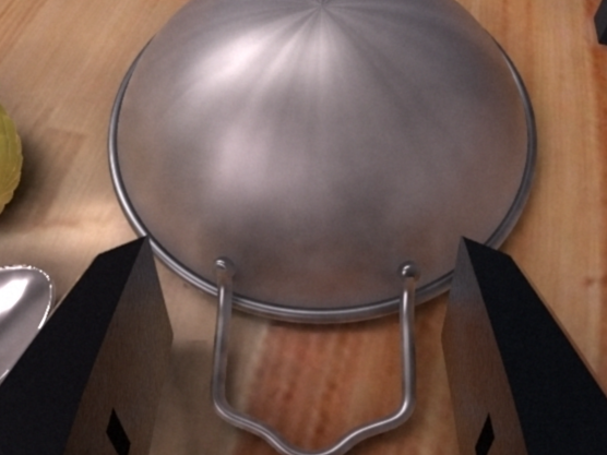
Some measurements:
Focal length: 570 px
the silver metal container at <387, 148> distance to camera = 9.6cm
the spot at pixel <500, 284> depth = 7.8cm
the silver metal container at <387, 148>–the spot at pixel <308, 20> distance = 2.8cm
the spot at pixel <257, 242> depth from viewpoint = 10.1cm
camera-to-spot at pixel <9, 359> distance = 9.9cm
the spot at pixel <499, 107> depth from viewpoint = 10.8cm
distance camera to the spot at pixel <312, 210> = 9.7cm
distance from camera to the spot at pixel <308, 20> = 9.9cm
